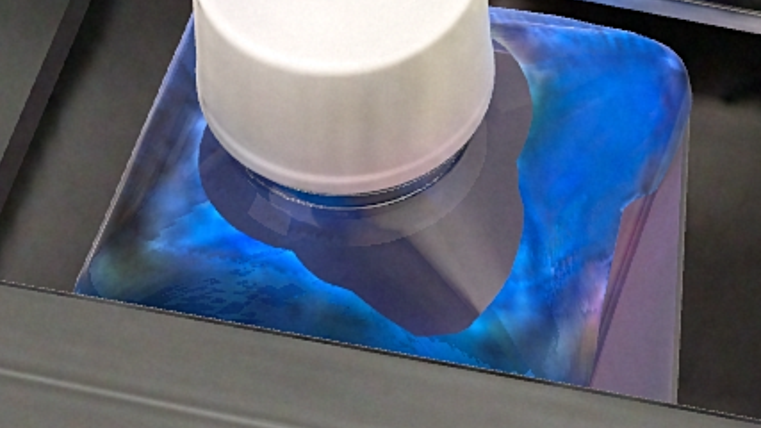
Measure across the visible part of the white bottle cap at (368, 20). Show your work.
Physical span ≈ 3.8 cm
Endpoints: (194, 29), (487, 14)
Span in the image = √((487 − 194)² + (29 − 14)²) = 293 px
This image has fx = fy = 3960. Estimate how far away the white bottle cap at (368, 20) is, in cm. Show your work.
Depth = focal length × physical span ÷ span in the image = 3960 × 3.8 ÷ 293 = 51.4 cm
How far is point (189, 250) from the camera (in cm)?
53.8
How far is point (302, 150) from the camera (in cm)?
51.9
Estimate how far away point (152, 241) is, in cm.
54.1
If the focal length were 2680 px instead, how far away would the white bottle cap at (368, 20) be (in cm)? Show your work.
Depth = focal length × physical span ÷ span in the image = 2680 × 3.8 ÷ 293 = 34.8 cm
